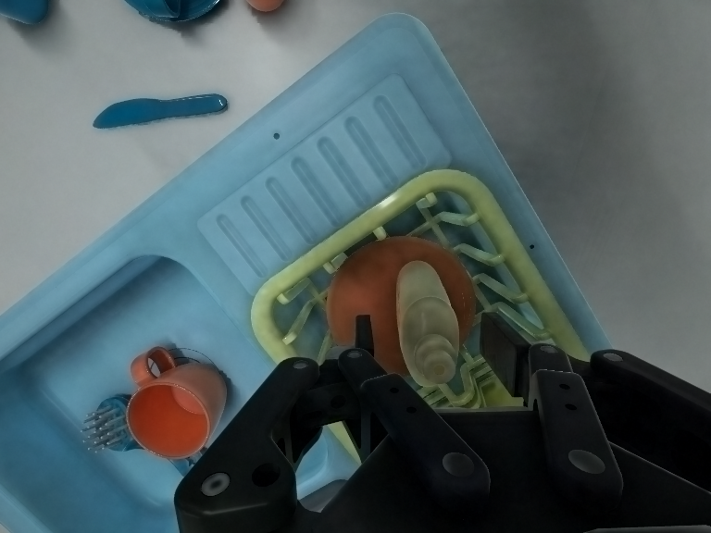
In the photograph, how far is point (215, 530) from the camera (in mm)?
66

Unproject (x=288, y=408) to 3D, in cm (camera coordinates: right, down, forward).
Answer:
(-1.9, 4.0, 9.8)

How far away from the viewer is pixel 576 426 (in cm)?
7.7

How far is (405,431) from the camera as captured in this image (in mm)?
77

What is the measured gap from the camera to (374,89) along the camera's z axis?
161 mm

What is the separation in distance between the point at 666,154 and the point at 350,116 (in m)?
0.257

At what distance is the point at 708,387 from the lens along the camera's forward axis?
302 mm

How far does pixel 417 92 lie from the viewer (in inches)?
6.42

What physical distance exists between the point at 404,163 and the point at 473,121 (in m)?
0.038

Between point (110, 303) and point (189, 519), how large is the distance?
0.237 m

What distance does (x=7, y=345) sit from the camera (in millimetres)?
199

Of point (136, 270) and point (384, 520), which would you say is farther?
point (136, 270)

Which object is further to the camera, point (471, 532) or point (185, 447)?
point (185, 447)

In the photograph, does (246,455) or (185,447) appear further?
(185,447)

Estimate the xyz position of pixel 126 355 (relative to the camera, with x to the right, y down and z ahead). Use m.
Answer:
(-0.175, 0.068, 0.265)

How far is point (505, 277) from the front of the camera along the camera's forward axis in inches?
8.84

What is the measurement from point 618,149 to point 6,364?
1.481 feet

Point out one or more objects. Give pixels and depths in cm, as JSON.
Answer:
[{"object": "orange cup", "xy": [157, 420], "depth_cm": 25.4}, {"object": "cream bottle", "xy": [414, 316], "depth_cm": 16.2}, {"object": "blue utensil", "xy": [110, 433], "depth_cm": 24.6}, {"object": "yellow green drainer basket", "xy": [437, 179], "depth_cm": 16.4}]
